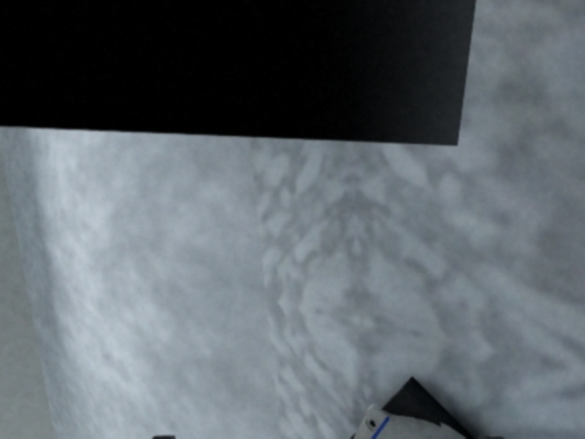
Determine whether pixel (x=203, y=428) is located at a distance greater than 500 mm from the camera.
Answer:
yes
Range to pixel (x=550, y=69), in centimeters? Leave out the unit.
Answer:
27.3
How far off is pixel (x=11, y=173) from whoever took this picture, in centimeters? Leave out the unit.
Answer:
154.0
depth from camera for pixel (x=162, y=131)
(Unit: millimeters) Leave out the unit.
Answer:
82
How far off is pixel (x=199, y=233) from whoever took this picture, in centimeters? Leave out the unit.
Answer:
63.5
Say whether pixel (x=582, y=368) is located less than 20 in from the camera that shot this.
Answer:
yes
